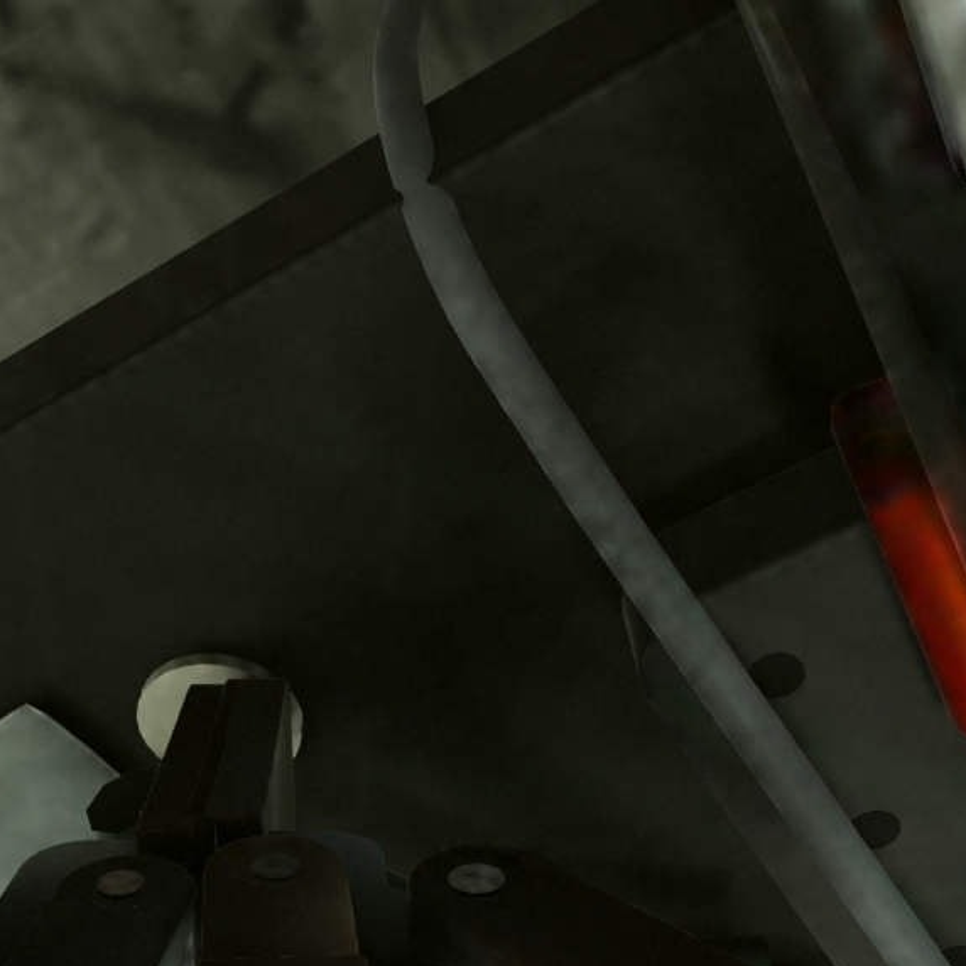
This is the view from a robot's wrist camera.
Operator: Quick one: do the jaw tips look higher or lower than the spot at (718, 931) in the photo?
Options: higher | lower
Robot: higher
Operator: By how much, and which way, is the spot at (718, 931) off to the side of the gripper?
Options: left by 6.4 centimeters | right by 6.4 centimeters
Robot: right by 6.4 centimeters
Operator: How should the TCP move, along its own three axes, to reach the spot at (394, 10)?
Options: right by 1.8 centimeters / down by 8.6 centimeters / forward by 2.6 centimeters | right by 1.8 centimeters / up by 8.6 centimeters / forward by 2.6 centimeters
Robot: right by 1.8 centimeters / up by 8.6 centimeters / forward by 2.6 centimeters
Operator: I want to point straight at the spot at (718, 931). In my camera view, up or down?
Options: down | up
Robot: down
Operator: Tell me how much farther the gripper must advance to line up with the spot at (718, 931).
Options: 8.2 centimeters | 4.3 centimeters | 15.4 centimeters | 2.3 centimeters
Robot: 2.3 centimeters
